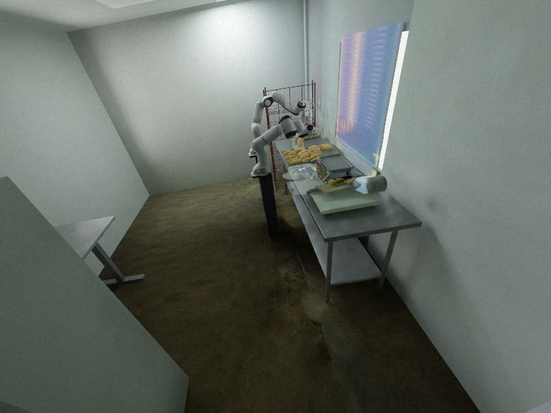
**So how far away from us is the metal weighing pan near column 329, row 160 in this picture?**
2.26 m

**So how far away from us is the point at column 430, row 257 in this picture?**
1.64 m

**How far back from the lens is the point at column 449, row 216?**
1.43 m

